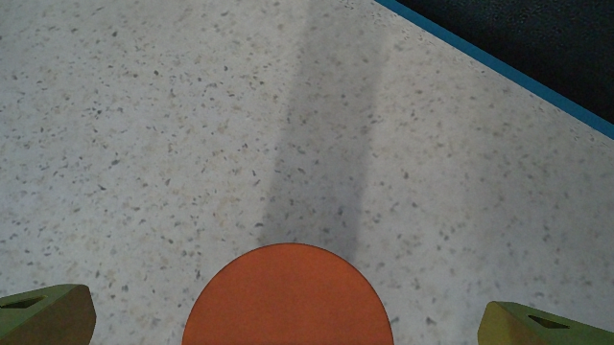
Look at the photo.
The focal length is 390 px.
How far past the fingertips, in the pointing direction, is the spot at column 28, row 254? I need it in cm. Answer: 9.3 centimetres.
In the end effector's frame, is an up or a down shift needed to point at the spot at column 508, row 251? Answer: Down.
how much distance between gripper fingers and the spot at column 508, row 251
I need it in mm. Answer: 167 millimetres.
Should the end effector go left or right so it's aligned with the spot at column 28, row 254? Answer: Left.
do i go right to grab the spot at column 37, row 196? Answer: No.
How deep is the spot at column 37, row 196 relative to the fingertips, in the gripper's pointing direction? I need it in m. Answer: 0.117 metres.
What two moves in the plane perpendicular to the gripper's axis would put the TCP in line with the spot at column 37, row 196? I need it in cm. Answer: 14.4 centimetres to the left, then 3.6 centimetres down.
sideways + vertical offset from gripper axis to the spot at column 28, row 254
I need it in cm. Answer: 14.1 centimetres to the left, then 5.7 centimetres down.
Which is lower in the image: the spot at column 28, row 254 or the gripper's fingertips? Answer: The gripper's fingertips.
